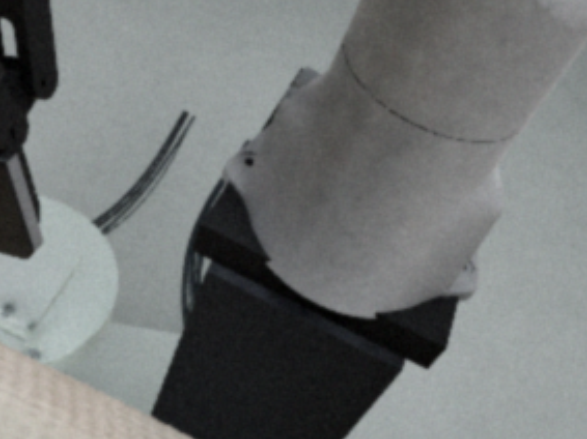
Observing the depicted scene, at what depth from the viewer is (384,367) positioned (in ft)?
1.609

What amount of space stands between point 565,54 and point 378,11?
88mm

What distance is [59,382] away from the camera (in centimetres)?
40.4

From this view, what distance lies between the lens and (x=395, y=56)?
0.369 m

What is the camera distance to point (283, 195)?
1.518 ft

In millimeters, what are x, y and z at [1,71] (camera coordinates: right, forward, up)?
(-77, 191, 39)

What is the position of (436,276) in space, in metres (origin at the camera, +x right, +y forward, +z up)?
(0.088, 0.478, -0.035)

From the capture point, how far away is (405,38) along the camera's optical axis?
1.183 feet

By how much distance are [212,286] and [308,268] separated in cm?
7.3

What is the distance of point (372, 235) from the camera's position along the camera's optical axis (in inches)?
17.19

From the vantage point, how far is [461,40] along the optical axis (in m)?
0.347

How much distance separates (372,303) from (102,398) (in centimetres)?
17.2

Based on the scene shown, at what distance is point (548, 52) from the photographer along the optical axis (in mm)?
352

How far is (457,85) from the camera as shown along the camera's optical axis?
1.190 ft

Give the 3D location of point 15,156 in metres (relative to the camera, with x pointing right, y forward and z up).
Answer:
(-0.081, 0.212, 0.018)

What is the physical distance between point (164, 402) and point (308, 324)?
192 millimetres
